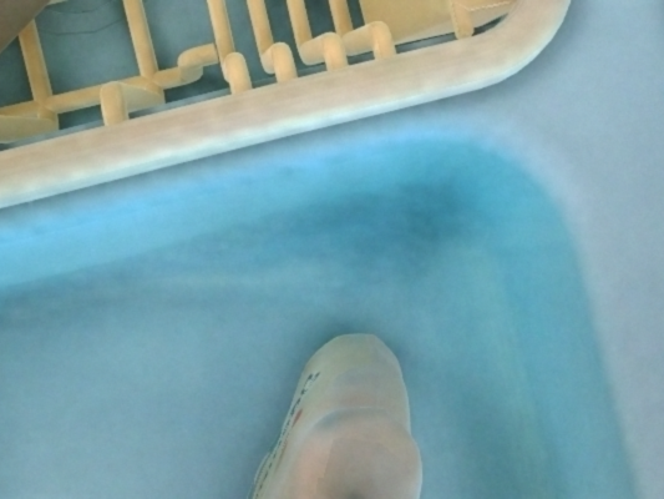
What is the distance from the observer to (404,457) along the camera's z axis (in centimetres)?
13.5

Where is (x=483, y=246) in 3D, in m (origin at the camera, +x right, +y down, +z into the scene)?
(0.034, -0.001, 0.200)

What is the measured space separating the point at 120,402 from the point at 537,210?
108 mm

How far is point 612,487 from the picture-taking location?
0.170 meters

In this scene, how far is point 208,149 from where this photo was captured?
0.149 m

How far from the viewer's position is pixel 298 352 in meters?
0.211

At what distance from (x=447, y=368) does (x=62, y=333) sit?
9.1cm

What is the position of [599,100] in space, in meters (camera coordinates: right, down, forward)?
(0.046, -0.026, 0.156)

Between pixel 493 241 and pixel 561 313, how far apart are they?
2.9cm

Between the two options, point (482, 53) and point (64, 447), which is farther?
point (64, 447)

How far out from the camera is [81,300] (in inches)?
8.25

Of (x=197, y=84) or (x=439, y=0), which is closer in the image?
(x=439, y=0)

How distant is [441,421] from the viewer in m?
0.211

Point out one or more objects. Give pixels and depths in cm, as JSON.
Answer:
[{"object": "yellow dish rack", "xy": [233, 114], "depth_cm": 14.7}]

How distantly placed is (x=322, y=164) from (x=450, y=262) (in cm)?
5.9

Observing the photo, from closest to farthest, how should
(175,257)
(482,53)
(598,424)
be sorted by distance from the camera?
(482,53) → (598,424) → (175,257)

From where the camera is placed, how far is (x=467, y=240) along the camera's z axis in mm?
203

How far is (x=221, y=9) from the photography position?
18.7cm
